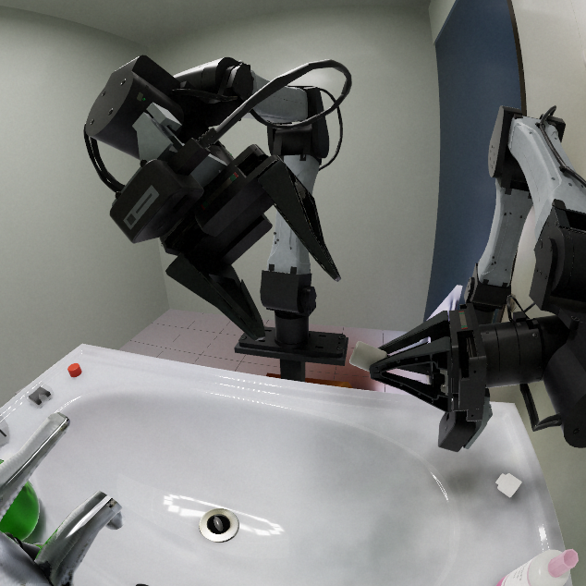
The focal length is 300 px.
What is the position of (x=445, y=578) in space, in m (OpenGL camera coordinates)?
(0.149, -0.277, -0.167)

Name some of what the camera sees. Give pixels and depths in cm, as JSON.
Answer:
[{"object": "sink drain stopper", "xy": [217, 527], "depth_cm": 34.3}]

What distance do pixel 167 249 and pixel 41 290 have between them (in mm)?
1678

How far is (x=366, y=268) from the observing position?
1986mm

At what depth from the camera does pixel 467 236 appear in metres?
1.165

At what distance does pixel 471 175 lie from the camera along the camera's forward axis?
1064 mm

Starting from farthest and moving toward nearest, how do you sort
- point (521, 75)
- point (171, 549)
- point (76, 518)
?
point (521, 75), point (171, 549), point (76, 518)

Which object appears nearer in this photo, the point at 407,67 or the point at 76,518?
the point at 76,518

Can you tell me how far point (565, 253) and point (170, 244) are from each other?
29.2 cm

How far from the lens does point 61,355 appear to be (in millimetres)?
1397

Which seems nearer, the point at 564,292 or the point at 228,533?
the point at 564,292

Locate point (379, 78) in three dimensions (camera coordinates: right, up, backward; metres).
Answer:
(0.539, 1.338, -1.471)

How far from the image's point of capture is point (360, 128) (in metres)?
1.636

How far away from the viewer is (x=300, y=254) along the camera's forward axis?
470 millimetres

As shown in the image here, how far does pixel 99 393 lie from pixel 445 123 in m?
1.925

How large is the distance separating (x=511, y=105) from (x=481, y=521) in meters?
1.037

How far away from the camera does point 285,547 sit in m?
0.317

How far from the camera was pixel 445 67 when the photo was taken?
118.1 centimetres
